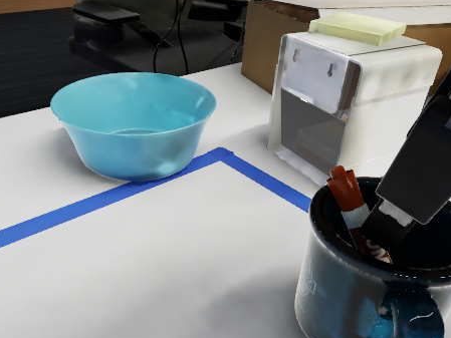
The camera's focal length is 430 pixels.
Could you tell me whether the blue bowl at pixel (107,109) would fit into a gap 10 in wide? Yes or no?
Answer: Yes
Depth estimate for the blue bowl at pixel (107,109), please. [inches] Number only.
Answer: 20.8
